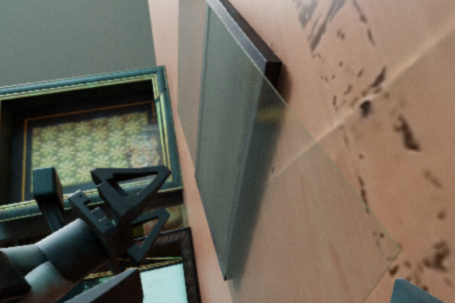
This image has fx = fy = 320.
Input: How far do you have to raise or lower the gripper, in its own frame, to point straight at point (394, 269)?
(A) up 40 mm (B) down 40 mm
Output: B
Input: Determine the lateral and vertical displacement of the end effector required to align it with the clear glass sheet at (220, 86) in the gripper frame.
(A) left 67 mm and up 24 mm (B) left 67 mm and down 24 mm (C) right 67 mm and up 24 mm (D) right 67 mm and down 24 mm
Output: A
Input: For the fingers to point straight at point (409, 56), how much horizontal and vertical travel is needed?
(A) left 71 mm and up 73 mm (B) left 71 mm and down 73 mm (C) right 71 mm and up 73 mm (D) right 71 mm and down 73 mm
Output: C
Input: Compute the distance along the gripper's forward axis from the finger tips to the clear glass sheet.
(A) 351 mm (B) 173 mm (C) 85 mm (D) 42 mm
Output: A
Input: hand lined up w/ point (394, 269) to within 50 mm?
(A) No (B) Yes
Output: A
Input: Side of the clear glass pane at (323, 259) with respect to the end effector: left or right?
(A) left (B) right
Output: B
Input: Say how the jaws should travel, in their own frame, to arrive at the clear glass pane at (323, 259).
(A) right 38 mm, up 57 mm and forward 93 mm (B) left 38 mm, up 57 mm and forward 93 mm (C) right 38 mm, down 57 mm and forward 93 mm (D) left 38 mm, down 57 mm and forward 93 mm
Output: C
